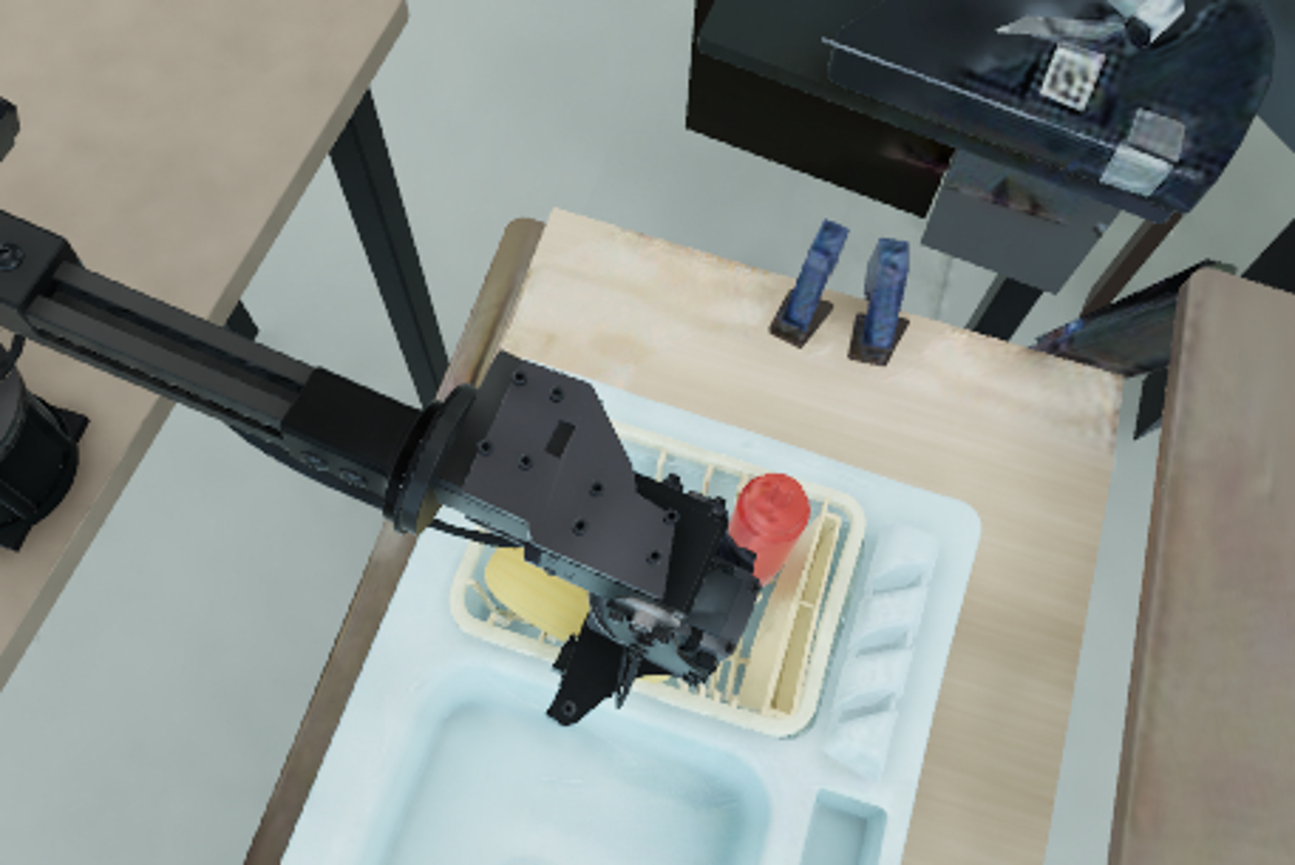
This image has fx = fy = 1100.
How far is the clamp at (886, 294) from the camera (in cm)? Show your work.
Actual span ~ 7.6 cm
Edge pixels: (872, 365), (897, 241)
Span in pixels = sqrt((897 - 872)**2 + (365 - 241)**2) = 126 px
Depth = focal length * actual span / span in pixels = 1100 * 7.6 / 126 = 66.3 cm
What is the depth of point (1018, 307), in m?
1.101
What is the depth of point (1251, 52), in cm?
86.4
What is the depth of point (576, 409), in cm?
32.3
